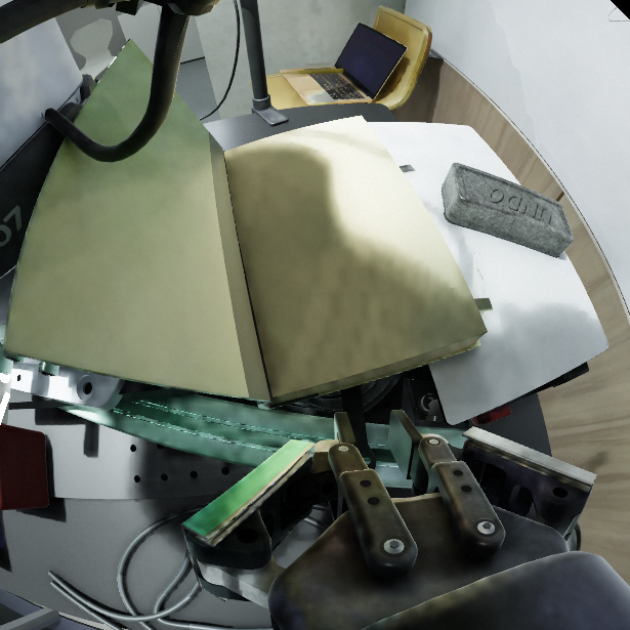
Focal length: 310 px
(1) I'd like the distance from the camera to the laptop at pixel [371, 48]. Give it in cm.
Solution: 73.5 cm
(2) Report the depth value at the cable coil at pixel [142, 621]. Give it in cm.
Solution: 13.7 cm
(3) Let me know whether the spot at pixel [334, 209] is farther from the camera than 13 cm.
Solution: yes
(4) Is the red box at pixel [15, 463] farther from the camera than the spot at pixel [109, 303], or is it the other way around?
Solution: the red box at pixel [15, 463]
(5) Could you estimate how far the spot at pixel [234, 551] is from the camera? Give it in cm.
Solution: 6.0 cm
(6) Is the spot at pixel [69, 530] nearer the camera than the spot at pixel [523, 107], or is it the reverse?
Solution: the spot at pixel [69, 530]
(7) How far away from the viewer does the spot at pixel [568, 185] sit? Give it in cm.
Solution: 43.5 cm
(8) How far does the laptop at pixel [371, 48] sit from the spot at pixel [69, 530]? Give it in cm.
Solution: 125.6 cm
